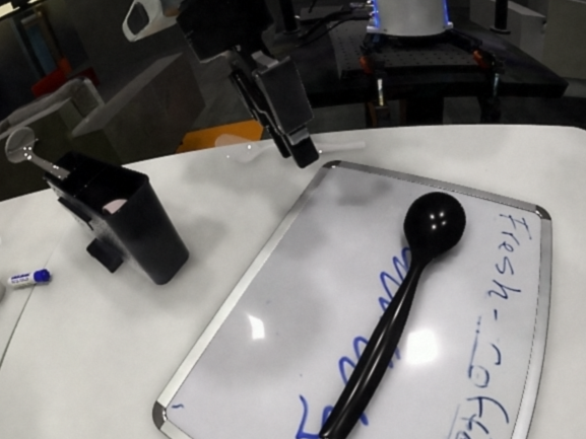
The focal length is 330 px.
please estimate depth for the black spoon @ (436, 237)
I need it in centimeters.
28.8
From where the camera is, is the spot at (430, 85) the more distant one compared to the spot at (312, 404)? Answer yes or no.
Yes
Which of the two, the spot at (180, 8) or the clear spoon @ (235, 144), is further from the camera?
clear spoon @ (235, 144)
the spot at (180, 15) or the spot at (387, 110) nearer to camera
spot at (180, 15)
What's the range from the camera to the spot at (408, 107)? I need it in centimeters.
58.5
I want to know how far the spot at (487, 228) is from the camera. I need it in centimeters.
28.8
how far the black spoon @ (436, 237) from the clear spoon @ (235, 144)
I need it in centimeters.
32.1
